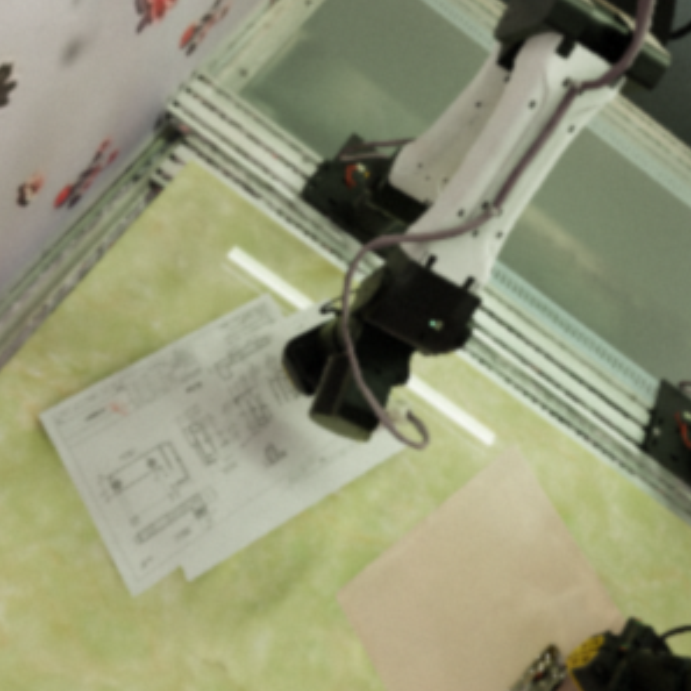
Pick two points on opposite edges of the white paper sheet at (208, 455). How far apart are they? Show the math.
Physical size ≈ 20.7 cm
Endpoints: (153, 353), (242, 518)
Apparent size = √((242 - 153)² + (518 - 353)²) = 187 px
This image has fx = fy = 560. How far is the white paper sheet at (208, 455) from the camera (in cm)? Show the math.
Depth = focal length × physical size / apparent size = 560 × 20.7 / 187 = 62.0 cm
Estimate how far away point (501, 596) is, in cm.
67.4
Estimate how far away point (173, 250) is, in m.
0.697
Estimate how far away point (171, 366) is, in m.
0.641
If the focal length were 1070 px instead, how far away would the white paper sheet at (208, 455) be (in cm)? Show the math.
Depth = focal length × physical size / apparent size = 1070 × 20.7 / 187 = 118.4 cm
